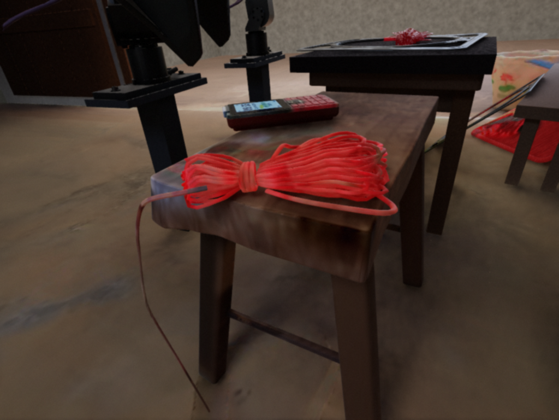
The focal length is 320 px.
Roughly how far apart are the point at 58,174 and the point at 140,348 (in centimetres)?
93.4

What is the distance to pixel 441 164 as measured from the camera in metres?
0.595

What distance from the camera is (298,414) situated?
0.379 m

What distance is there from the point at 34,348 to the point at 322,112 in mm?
546

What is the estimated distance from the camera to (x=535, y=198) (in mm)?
762

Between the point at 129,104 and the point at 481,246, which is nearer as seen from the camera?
the point at 129,104

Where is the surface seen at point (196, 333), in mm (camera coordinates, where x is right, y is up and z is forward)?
(-127, -189, 492)

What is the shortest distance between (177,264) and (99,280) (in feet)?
0.479

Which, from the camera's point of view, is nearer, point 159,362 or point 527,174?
point 159,362

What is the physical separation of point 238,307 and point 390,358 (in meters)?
0.242

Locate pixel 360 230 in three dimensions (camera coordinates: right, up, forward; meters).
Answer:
(0.043, -0.011, 0.170)

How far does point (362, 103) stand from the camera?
1.361 ft

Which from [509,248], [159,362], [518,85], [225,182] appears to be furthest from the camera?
[518,85]

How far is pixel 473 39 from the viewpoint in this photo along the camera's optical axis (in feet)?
1.910

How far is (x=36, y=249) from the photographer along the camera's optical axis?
729 millimetres

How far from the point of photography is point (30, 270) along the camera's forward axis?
0.661m

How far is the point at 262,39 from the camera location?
92.5 centimetres
